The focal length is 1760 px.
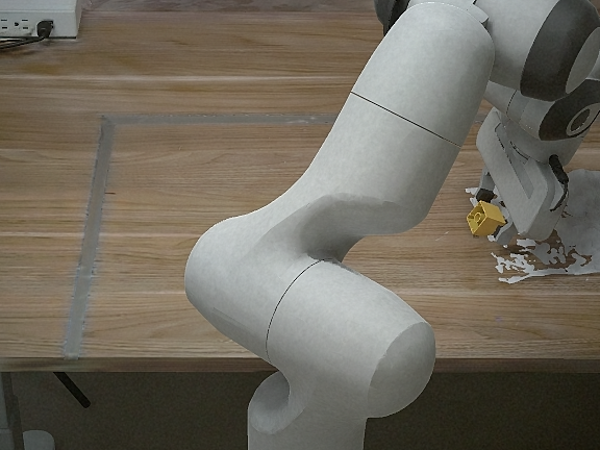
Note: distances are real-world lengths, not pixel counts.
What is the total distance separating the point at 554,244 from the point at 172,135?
53.5cm

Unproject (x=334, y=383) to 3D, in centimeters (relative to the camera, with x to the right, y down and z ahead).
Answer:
(3.0, 13.6, 150.4)

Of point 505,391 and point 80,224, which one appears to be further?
point 505,391

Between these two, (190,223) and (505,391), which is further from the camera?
(505,391)

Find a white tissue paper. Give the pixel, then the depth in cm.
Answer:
[591,198], 223.9 cm

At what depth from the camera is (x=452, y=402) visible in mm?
3192

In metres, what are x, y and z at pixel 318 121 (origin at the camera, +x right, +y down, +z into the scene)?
(0.025, -0.140, 2.378)

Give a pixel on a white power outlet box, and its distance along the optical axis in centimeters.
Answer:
[29, 17], 250.6 centimeters

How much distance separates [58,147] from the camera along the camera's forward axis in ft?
7.64

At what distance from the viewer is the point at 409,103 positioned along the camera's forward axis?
1.50 meters

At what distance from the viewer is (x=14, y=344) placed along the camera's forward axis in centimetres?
203.4

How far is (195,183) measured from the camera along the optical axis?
2.27 m

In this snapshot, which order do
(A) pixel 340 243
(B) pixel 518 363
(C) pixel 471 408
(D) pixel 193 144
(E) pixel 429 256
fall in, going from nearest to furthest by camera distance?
(A) pixel 340 243, (B) pixel 518 363, (E) pixel 429 256, (D) pixel 193 144, (C) pixel 471 408

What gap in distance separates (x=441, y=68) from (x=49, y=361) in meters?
0.72

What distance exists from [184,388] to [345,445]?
1.63 metres

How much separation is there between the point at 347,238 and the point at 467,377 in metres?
1.71

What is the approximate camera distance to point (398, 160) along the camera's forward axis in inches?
59.40

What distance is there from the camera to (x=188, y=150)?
2.33m

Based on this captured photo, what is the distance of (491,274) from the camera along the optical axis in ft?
7.00
